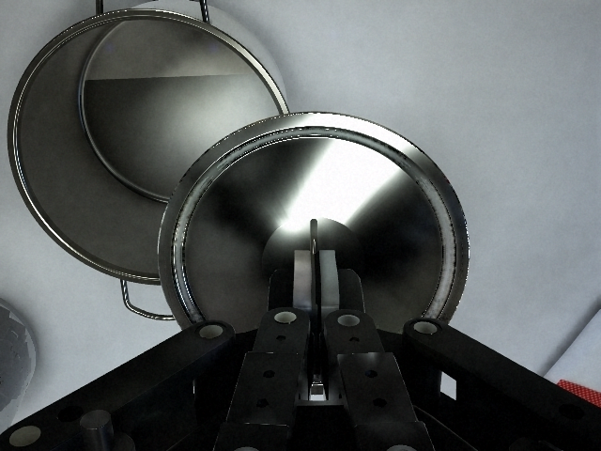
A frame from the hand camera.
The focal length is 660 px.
Input: How far away does pixel (322, 72) sit from the point where this was shot (cm)?
Output: 27.5 cm
Input: How far away does pixel (38, 181) sit from the point where this was shot (cm)?
Output: 23.1 cm
Input: How far away does pixel (240, 89) sit from the point where this was shot (cm)?
Output: 27.6 cm
Input: How far away does pixel (341, 41) sit from the point where this was shot (cm)?
Output: 27.0 cm
